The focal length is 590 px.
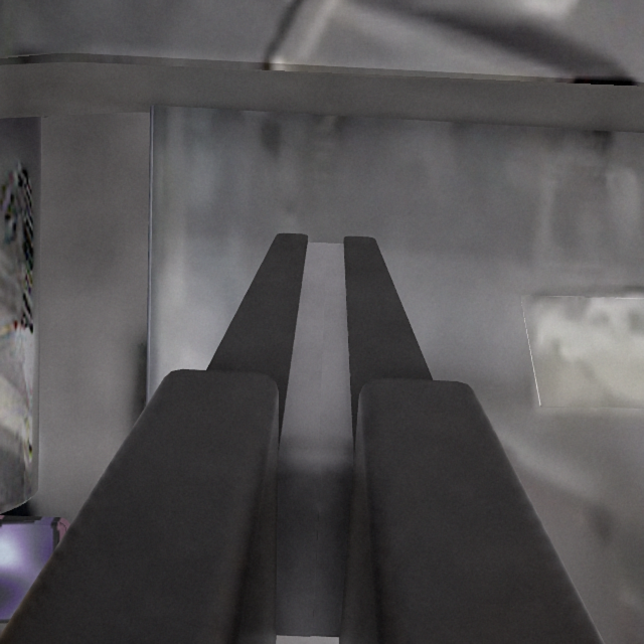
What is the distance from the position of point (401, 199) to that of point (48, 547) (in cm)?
36.5

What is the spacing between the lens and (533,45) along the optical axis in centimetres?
12.3

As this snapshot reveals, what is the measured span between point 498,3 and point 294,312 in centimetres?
9.9

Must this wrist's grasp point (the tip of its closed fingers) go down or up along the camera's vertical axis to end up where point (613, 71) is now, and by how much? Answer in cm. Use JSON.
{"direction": "up", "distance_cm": 4.9}

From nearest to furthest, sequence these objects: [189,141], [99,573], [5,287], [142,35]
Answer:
[99,573], [142,35], [189,141], [5,287]

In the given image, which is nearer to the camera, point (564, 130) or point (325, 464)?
point (325, 464)

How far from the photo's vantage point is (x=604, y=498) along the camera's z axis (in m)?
0.176

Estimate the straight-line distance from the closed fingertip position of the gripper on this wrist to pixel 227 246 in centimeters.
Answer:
8.5

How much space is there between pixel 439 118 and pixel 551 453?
10.1 cm

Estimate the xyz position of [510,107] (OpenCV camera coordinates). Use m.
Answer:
(0.046, -0.052, 0.144)

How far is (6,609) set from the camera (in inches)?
15.78

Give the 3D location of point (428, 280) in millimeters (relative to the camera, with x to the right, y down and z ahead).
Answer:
(30, -12, 167)

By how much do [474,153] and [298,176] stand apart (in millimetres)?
49

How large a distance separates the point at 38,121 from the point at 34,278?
0.068m

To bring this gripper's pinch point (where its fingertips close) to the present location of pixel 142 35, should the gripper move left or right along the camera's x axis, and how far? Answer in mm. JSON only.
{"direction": "left", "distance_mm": 37}

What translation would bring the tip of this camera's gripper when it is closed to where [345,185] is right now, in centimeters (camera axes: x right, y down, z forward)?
(0.6, -3.4, 7.8)

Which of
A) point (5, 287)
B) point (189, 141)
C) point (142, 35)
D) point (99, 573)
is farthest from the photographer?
point (5, 287)

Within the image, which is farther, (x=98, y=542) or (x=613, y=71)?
(x=613, y=71)

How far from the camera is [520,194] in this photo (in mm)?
165

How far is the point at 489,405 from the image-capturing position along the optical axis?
17.2 centimetres

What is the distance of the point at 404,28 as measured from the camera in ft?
0.402

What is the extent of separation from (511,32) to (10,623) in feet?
0.438

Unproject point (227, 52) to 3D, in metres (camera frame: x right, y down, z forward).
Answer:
(-0.020, -0.056, 0.123)

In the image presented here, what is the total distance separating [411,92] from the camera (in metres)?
0.135

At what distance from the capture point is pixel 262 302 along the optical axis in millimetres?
60

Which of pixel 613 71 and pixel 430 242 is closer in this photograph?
pixel 613 71

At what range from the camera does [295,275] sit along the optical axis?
68mm
